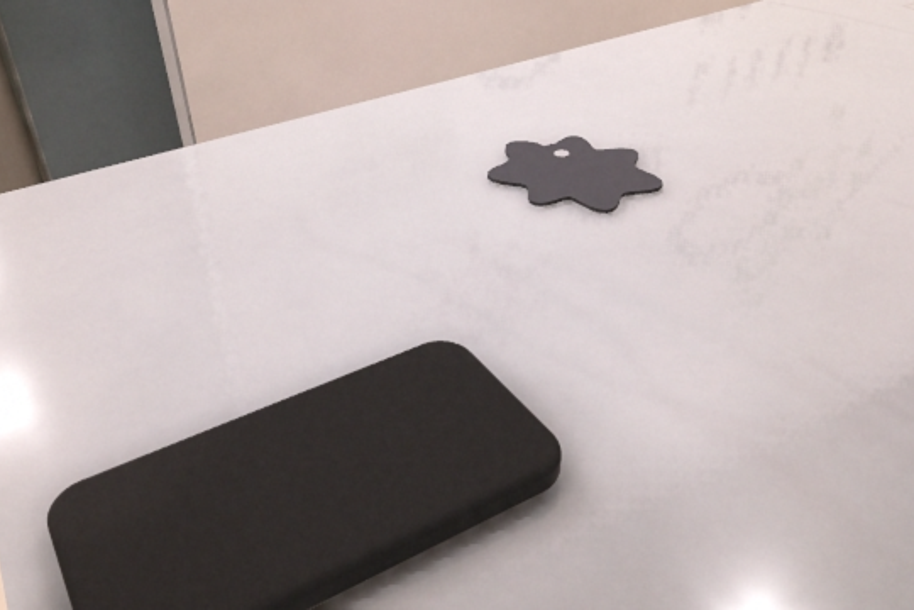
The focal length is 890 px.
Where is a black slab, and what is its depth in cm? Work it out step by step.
Pixel: (203, 536)
Edge pixels: (67, 595), (529, 410)
Apparent span = sqrt((529 - 67)^2 + (595 - 410)^2) = 498 px
Real span ≈ 15.8 cm
Depth = focal length * real span / apparent span = 890 * 15.8 / 498 = 28.2 cm
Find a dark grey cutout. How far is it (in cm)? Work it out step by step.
Pixel: (549, 185)
Edge pixels: (499, 165), (661, 182)
Apparent span = sqrt((661 - 499)^2 + (182 - 165)^2) = 163 px
Real span ≈ 8.4 cm
Depth = focal length * real span / apparent span = 890 * 8.4 / 163 = 45.9 cm
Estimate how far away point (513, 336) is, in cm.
36.6
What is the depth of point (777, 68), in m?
0.569
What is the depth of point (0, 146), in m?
1.452
